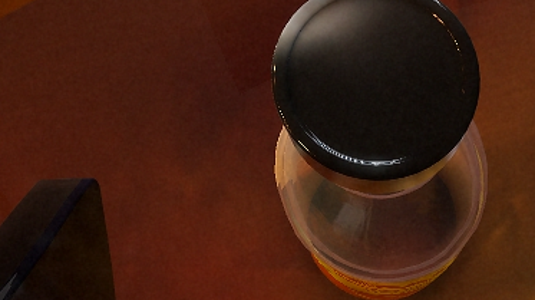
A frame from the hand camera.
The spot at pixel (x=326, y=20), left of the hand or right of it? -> My answer: left.
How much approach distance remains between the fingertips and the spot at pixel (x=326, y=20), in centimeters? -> 3.9 cm forward.
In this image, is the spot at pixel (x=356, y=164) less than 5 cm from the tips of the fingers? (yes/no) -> Yes
